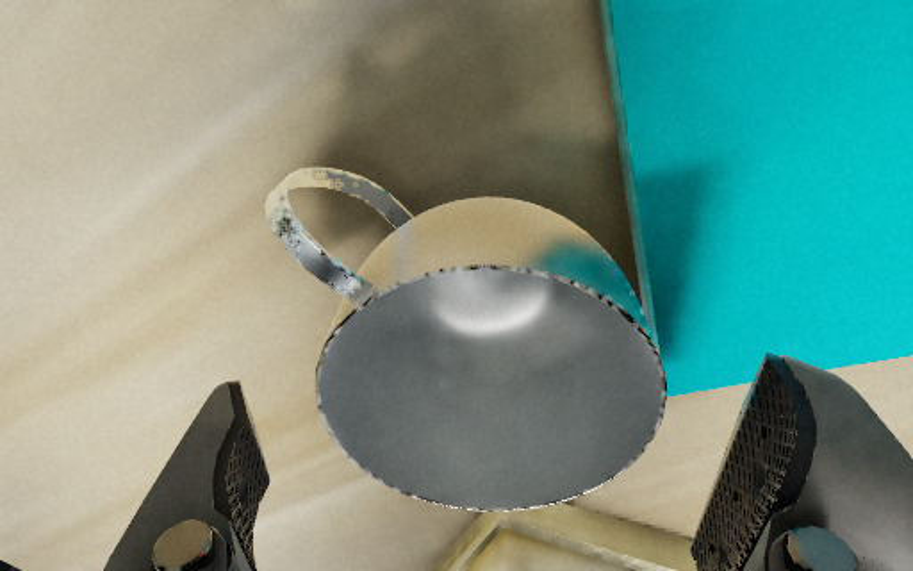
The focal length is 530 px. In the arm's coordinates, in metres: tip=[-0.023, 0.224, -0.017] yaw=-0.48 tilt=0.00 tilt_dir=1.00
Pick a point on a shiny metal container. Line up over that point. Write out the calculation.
Shiny metal container: pixel (553, 364)
Spot straight below the gripper: (488, 271)
Error right in the image ≈ 0.021 m
Error up in the image ≈ -0.027 m
Image right, in the arm's axes = (cos(yaw), sin(yaw)) = (cos(-0.48), sin(-0.48)) = (0.887, -0.462)
Image up, in the arm's axes = (-sin(yaw), cos(yaw)) = (0.462, 0.887)
Move = error right × image right + error up × image up = 0.021 × (0.887, -0.462) + (-0.027) × (0.462, 0.887) = (0.006, -0.034) m
New position = tip + move = (-0.023, 0.224) + (0.006, -0.034) = (-0.017, 0.190) m
Length of the move = √(0.006² + (-0.034)²) = 0.035 m
Lined up before moving (within 0.02 m)? 0.035 ≥ 0.02, so no
